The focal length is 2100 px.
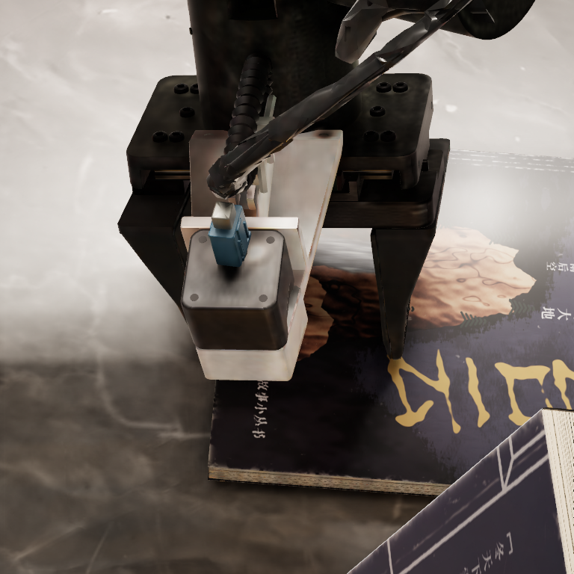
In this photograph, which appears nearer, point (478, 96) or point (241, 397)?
point (241, 397)

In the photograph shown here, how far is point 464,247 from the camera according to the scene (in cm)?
81.9

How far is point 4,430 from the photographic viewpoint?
796 mm

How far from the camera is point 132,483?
31.00 inches

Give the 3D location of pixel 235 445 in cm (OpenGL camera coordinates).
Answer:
(-1.9, -5.9, -77.7)

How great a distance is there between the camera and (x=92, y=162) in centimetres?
85.2

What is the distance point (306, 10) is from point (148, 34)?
7.66 inches

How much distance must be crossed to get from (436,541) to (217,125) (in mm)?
334

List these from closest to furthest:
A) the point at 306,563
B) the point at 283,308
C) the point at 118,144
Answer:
1. the point at 283,308
2. the point at 306,563
3. the point at 118,144

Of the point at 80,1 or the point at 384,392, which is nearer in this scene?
the point at 384,392

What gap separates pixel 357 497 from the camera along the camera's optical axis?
2.580 ft

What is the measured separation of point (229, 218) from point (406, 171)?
94 mm

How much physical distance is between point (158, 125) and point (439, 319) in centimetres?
13.7

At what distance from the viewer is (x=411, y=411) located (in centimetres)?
78.6

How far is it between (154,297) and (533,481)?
1.484 feet

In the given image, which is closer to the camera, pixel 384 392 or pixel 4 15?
pixel 384 392

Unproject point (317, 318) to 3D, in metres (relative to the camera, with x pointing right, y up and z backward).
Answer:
(0.012, -0.012, -0.802)

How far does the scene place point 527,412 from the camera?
2.583 ft

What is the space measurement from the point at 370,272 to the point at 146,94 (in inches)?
5.08

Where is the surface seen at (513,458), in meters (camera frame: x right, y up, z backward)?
(0.042, -0.032, -0.391)

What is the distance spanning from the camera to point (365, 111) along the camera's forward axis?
2.441ft

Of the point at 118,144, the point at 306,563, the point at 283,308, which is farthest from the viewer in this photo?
the point at 118,144

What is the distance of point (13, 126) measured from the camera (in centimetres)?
85.9
